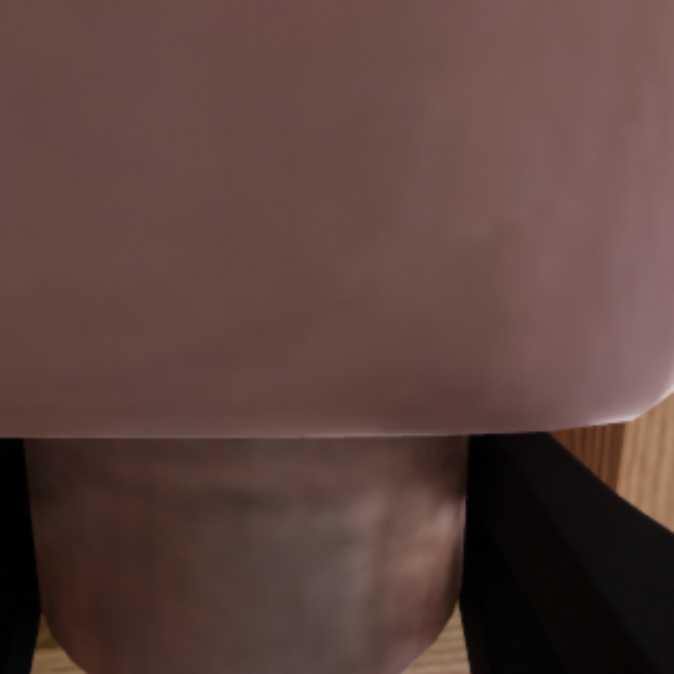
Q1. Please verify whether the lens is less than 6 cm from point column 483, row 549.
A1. no

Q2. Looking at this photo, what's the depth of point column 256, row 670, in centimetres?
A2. 10 cm

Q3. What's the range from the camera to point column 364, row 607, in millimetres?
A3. 96 mm

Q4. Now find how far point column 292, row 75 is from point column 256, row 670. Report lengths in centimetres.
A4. 6 cm

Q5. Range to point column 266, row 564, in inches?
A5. 4 in

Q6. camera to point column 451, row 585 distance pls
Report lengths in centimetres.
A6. 11 cm

